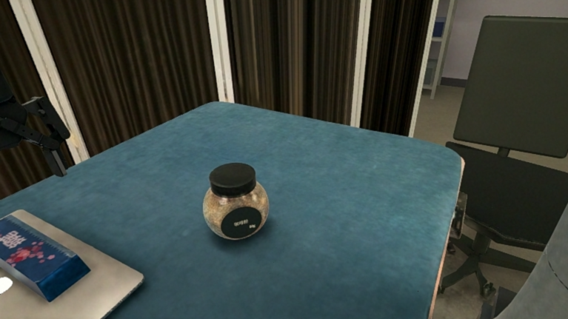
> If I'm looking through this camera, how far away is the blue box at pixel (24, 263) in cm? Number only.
39.5
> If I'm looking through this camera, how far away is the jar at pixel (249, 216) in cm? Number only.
46.6
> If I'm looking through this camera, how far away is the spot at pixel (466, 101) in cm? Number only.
119.7
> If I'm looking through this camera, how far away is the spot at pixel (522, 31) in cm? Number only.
103.0
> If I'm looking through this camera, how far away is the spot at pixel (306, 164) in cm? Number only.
67.2
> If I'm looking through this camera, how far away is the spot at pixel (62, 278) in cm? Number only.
39.4
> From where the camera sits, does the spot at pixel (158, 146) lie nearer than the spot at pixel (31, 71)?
Yep
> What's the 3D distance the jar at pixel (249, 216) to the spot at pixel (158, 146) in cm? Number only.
39.4
